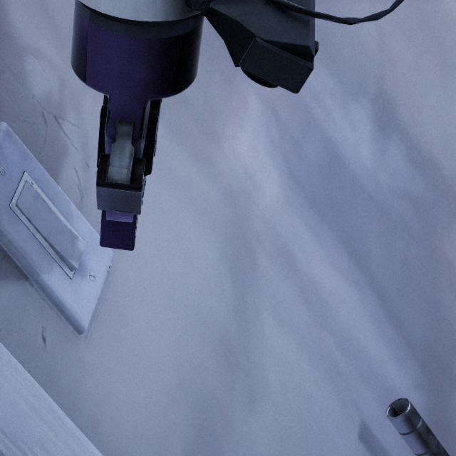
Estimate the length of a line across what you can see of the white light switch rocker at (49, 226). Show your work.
Real span: about 5.9 cm
Opposite edges: (19, 194), (80, 259)
Span in pixels = sqrt((80 - 19)^2 + (259 - 194)^2) = 89 px
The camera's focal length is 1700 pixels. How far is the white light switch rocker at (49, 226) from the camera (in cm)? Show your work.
Distance from the camera = focal length * real span / span in pixels = 1700 * 5.9 / 89 = 112.7 cm
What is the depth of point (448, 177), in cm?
170.1
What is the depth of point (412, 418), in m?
1.338
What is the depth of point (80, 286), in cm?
108.2
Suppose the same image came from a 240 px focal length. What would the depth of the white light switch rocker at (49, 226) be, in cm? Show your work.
Distance from the camera = focal length * real span / span in pixels = 240 * 5.9 / 89 = 15.9 cm
